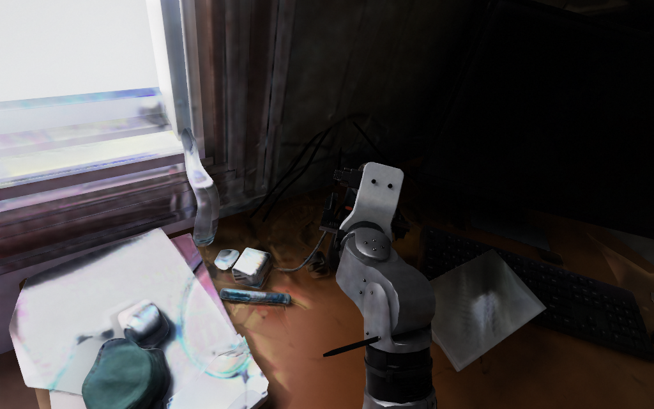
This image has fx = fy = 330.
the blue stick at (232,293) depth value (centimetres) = 50.8
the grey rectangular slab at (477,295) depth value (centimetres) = 47.0
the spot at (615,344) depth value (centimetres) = 58.5
